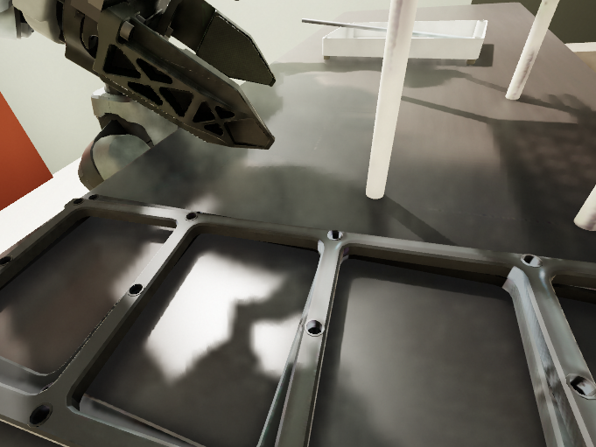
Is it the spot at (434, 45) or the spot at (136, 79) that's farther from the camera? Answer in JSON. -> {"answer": "spot at (434, 45)"}
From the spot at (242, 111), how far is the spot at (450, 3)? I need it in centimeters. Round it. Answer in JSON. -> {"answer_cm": 197}
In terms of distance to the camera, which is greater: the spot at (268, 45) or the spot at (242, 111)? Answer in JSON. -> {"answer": "spot at (268, 45)"}
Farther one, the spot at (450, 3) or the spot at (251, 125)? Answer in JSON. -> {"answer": "spot at (450, 3)"}
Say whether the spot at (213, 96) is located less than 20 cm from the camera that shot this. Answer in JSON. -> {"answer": true}
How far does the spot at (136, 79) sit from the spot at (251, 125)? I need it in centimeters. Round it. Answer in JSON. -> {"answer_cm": 5}
